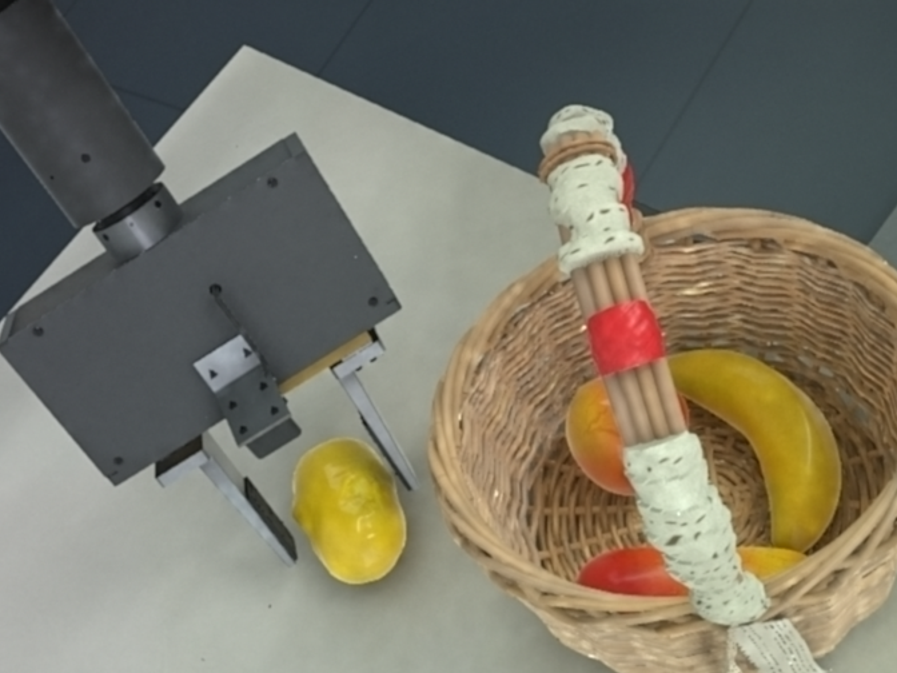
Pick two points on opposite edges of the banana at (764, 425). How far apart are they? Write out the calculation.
Actual span ≈ 9.7 cm
Edges: (716, 349), (827, 526)
Span in the image = sqrt((827 - 716)^2 + (526 - 349)^2) = 209 px
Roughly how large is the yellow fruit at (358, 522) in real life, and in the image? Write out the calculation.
Actual span ≈ 7.4 cm
Edges: (312, 449), (389, 570)
Span in the image = sqrt((389 - 312)^2 + (570 - 449)^2) = 143 px
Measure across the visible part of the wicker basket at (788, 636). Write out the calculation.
Actual span ≈ 20.1 cm
Edges: (572, 648), (793, 216)
Span in the image = sqrt((793 - 572)^2 + (648 - 216)^2) = 485 px
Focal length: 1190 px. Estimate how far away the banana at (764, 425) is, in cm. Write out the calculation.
Depth = focal length * actual span / span in the image = 1190 * 9.7 / 209 = 55.2 cm
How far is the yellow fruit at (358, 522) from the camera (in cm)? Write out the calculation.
Depth = focal length * actual span / span in the image = 1190 * 7.4 / 143 = 61.6 cm
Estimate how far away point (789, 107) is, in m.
1.606
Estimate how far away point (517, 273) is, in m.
0.662
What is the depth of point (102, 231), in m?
0.501
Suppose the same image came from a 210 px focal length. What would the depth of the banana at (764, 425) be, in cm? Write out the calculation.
Depth = focal length * actual span / span in the image = 210 * 9.7 / 209 = 9.7 cm
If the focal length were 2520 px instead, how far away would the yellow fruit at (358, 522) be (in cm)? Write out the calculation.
Depth = focal length * actual span / span in the image = 2520 * 7.4 / 143 = 130.4 cm
